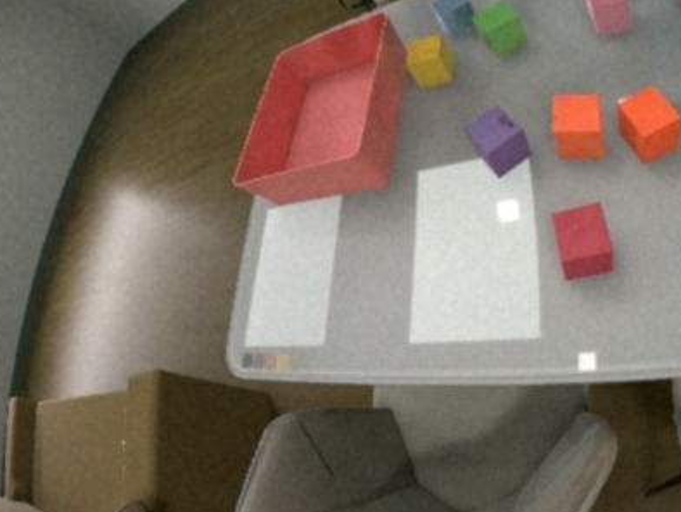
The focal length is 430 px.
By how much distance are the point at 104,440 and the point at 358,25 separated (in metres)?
1.749

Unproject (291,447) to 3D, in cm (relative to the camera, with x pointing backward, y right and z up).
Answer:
(-56.6, -7.2, -26.9)

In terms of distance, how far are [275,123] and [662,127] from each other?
2.133ft

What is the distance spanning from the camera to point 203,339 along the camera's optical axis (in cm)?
196.7

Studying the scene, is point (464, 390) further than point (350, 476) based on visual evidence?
Yes

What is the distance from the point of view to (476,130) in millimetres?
525

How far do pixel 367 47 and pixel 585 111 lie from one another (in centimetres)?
45.5

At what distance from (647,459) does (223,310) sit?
177.1cm

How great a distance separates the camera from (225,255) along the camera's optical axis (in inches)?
82.57

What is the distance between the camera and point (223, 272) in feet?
6.740

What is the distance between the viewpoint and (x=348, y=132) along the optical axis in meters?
0.748

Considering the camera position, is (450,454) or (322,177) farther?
(450,454)

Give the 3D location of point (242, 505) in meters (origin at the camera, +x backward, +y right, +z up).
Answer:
(-0.462, -0.126, -0.306)

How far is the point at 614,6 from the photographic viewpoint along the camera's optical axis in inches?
18.58

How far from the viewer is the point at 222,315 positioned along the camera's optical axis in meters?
1.945

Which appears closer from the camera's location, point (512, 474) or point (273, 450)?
point (273, 450)

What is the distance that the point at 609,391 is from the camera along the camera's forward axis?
947 millimetres
